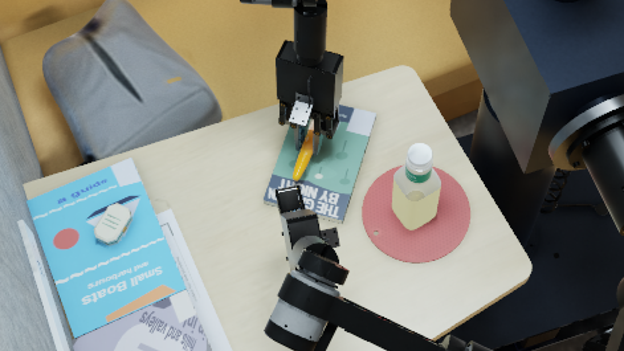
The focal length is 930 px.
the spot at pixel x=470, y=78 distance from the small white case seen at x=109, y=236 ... 3 feet
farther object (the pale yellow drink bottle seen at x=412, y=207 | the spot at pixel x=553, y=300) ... The spot at pixel x=553, y=300
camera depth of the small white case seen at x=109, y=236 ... 5 feet
